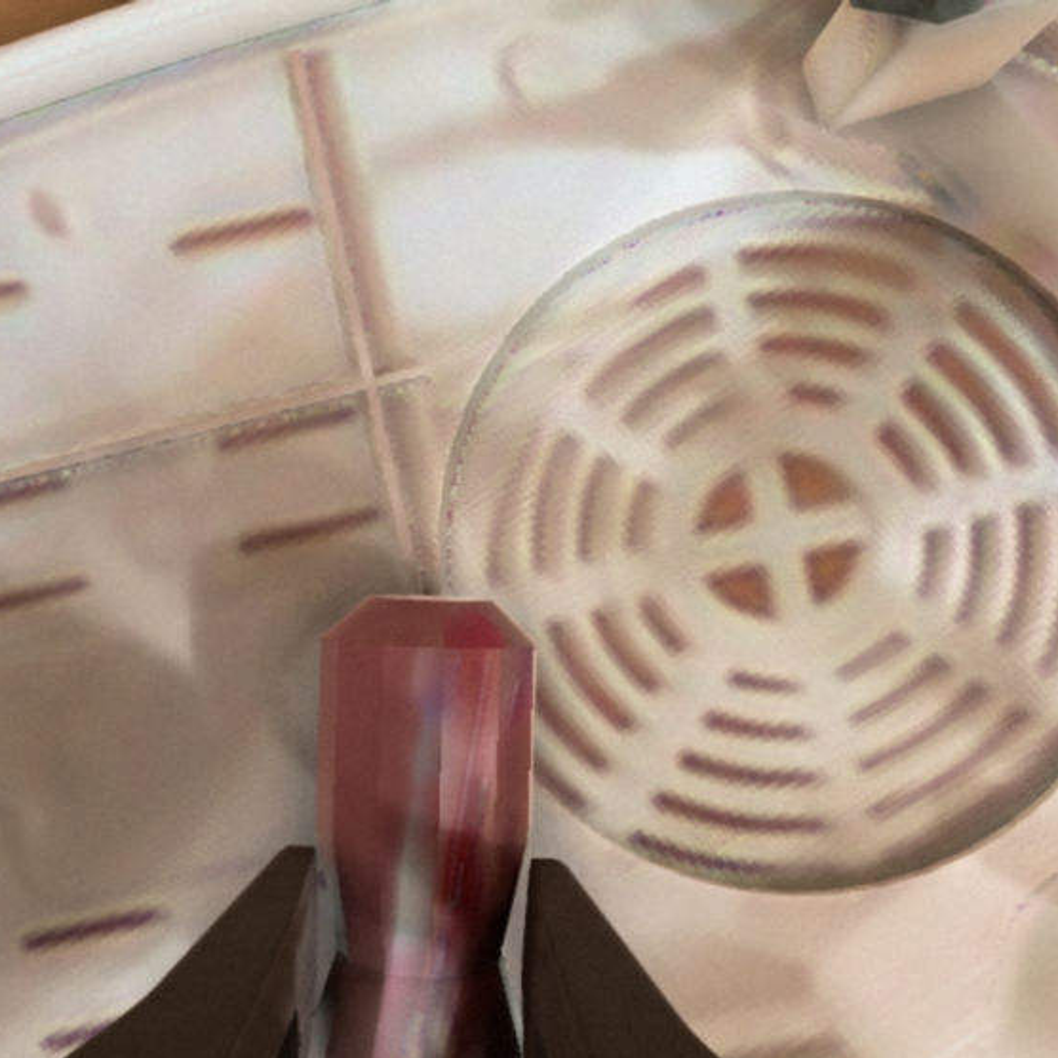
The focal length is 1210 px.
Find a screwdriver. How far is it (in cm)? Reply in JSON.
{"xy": [455, 862], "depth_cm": 10.8}
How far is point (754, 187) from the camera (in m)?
0.13
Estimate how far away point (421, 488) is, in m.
0.13
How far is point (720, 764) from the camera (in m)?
0.13
